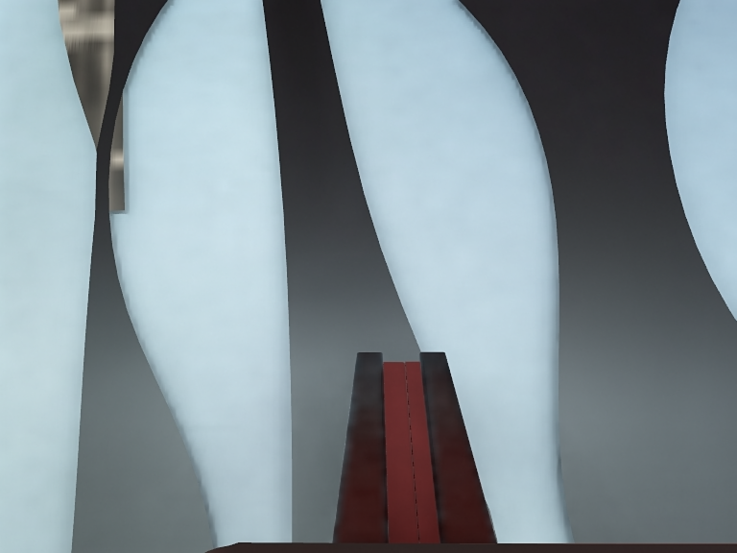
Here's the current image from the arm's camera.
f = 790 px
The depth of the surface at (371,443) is 0.09 meters.
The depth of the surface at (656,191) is 0.17 meters.
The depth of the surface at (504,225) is 0.17 meters.
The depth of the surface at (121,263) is 0.17 meters.
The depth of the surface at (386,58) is 0.18 meters.
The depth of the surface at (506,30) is 0.18 meters.
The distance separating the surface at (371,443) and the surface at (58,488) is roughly 0.09 meters.
